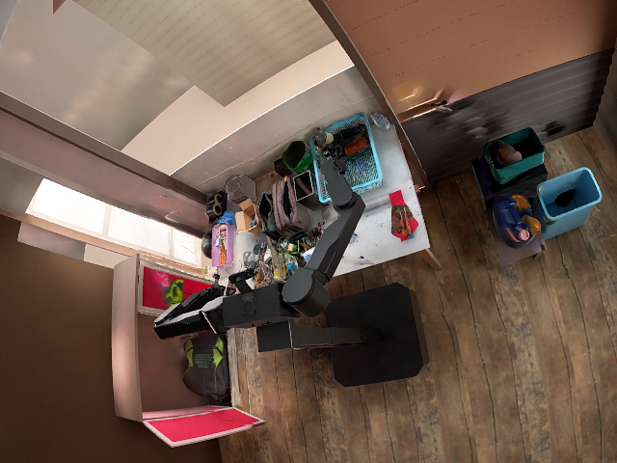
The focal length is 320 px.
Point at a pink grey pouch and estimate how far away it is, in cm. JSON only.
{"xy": [281, 207], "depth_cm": 155.5}
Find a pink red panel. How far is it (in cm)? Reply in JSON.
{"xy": [169, 430], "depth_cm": 173.3}
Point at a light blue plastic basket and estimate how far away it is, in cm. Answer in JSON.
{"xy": [335, 124], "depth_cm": 154.5}
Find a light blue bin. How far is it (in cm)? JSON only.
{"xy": [549, 224], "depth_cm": 145.1}
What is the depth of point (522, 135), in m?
1.480
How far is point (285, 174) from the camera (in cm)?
177.5
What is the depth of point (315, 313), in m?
1.000
